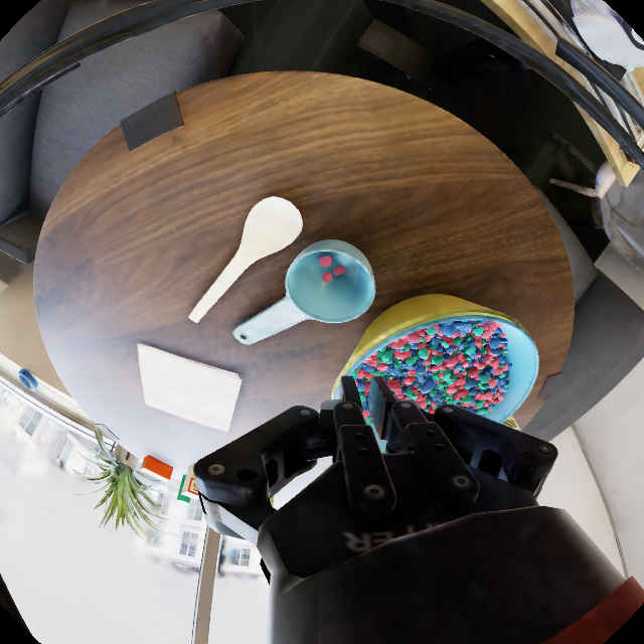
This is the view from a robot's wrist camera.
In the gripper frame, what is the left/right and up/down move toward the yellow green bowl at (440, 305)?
Right: 5.7 cm, up: 4.7 cm.

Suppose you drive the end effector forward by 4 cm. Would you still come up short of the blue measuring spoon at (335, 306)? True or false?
True.

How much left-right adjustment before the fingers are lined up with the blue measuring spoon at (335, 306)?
Left: 1.0 cm.

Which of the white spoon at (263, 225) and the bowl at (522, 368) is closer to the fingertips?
The white spoon.

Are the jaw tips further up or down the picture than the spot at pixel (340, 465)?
Up.

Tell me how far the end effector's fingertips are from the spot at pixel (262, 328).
About 11.0 cm.

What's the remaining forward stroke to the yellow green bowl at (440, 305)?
About 2.5 cm.

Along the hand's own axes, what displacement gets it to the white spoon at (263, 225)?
Left: 6.3 cm, up: 10.1 cm, forward: 5.5 cm.

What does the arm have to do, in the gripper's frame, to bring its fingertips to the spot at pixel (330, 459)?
Left: 0.3 cm, down: 22.1 cm, forward: 21.7 cm.

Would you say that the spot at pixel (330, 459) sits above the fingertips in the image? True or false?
False.

